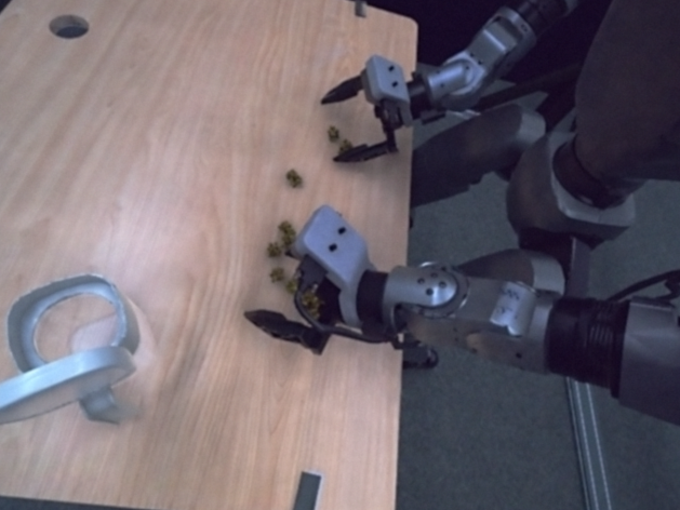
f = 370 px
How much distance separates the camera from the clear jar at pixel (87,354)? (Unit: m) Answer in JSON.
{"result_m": 0.207}

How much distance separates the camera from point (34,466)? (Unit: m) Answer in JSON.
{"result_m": 0.320}

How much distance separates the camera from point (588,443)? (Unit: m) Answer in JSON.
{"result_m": 1.056}

